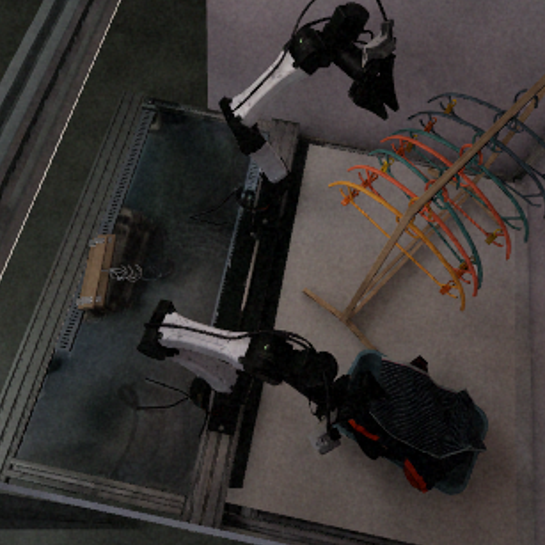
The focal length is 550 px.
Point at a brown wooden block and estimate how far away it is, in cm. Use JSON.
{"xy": [89, 304], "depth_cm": 145.6}
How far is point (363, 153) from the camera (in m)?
1.80
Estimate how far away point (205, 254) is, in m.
1.58
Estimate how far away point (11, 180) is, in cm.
53.0
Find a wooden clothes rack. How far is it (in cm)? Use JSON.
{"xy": [529, 94], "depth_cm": 111.8}
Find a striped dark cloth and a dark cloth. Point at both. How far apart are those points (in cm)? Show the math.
Striped dark cloth: at (435, 419), depth ≈ 125.5 cm
Dark cloth: at (423, 466), depth ≈ 121.1 cm
Gap in the image plane ≈ 10.0 cm
Depth gap = 125.5 − 121.1 = 4.4 cm
Straight-line distance = √(gap in the image plane² + depth gap²) = √(10.0² + 4.4²) = 10.9 cm
